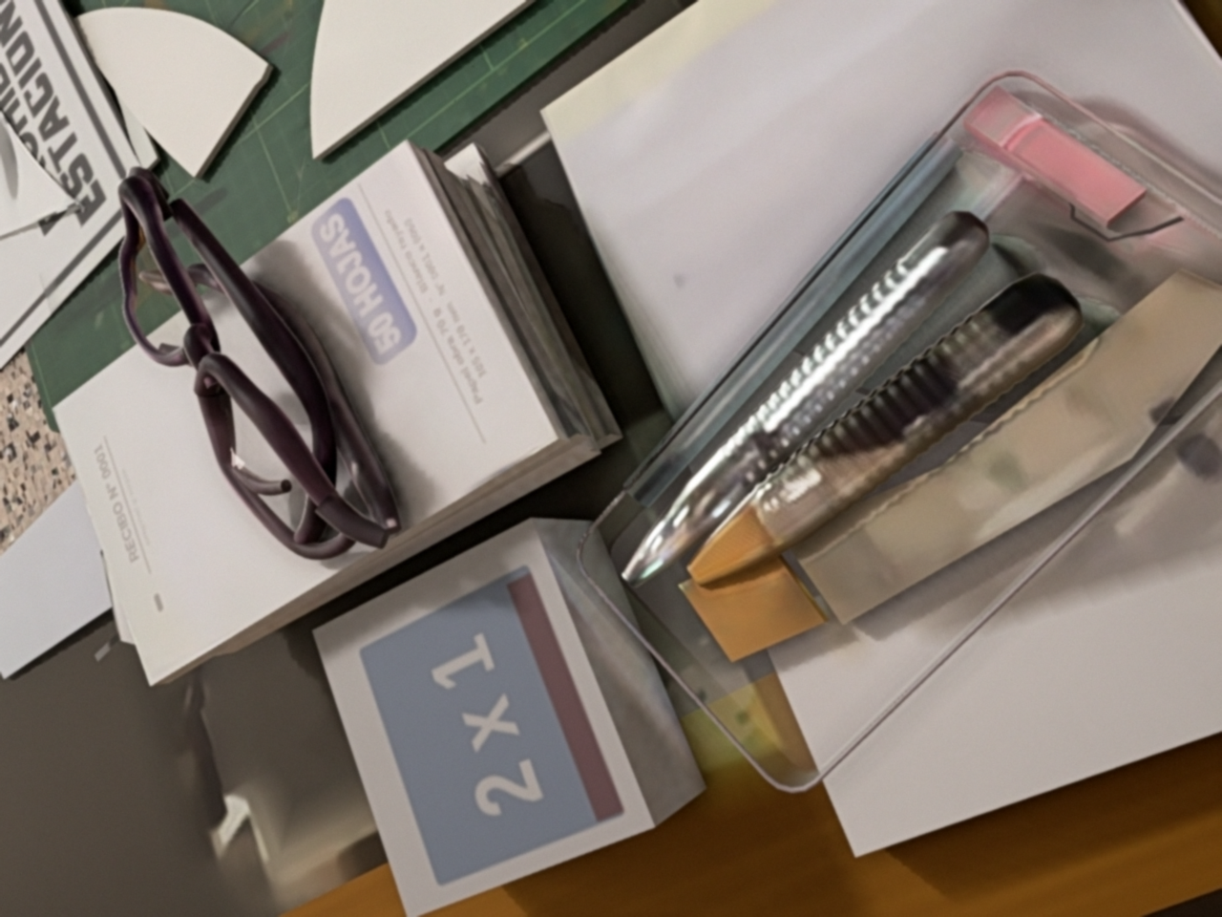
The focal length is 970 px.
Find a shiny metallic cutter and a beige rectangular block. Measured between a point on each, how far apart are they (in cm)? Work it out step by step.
Shiny metallic cutter: at (910, 289), depth ≈ 25.4 cm
Beige rectangular block: at (1112, 422), depth ≈ 24.0 cm
Offset across the image ≈ 5.8 cm
Depth offset = 25.4 - 24.0 = 1.4 cm
Straight-line distance = √(offset across the image² + depth offset²) = √(5.8² + 1.4²) = 6.0 cm
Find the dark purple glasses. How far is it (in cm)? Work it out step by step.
Pixel: (162, 319)
Opposite edges: (124, 178), (357, 541)
Apparent size = √((357 - 124)² + (541 - 178)²) = 431 px
Actual size ≈ 12.8 cm
Depth = focal length × actual size / apparent size = 970 × 12.8 / 431 = 28.8 cm
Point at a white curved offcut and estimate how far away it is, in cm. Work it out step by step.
Pixel: (194, 83)
Opposite edges: (129, 110), (192, 17)
Apparent size = √((192 - 129)² + (110 - 17)²) = 112 px
Actual size ≈ 4.9 cm
Depth = focal length × actual size / apparent size = 970 × 4.9 / 112 = 42.4 cm
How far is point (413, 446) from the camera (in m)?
0.281
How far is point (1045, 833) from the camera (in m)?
0.263
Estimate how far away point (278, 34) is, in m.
0.395
